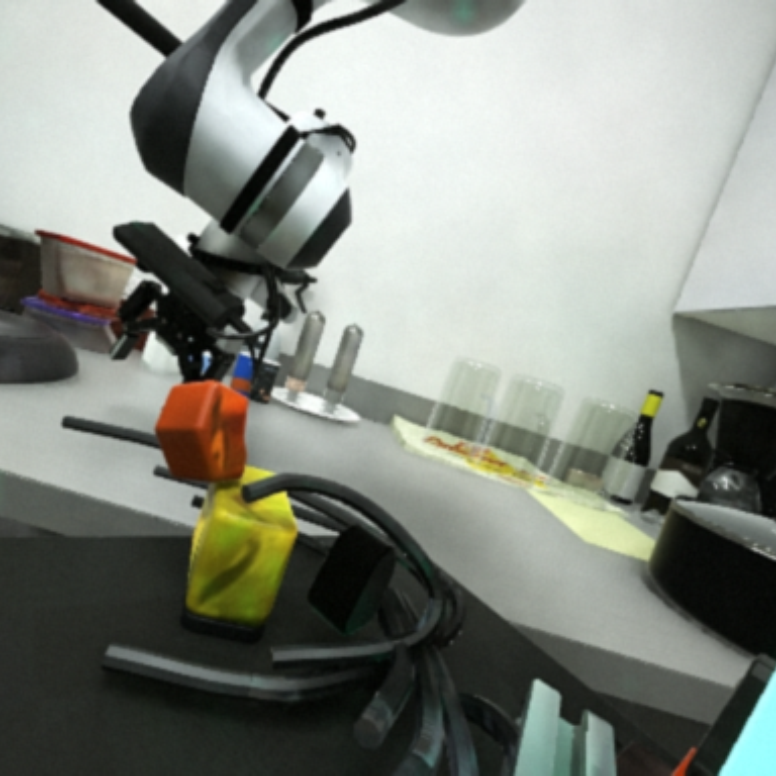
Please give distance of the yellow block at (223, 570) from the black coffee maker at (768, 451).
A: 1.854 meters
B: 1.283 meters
B: 1.283 meters
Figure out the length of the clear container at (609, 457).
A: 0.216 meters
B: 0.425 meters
A: 0.216 meters
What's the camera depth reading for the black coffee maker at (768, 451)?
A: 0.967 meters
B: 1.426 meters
A: 0.967 meters
